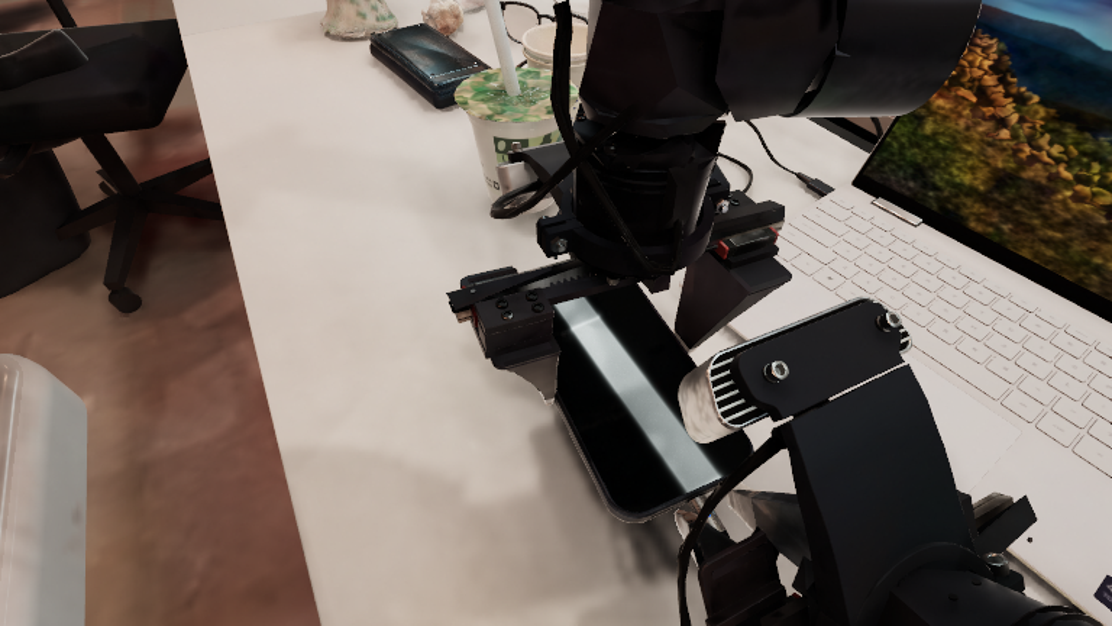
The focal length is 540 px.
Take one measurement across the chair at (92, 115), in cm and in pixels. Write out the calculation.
Real size ≈ 82.4 cm
Opposite edges: (67, 8), (138, 308)
Size in pixels = sqrt((138 - 67)^2 + (308 - 8)^2) = 308 px
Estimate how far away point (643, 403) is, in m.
0.29
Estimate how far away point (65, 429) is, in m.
0.35
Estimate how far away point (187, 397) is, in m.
1.21
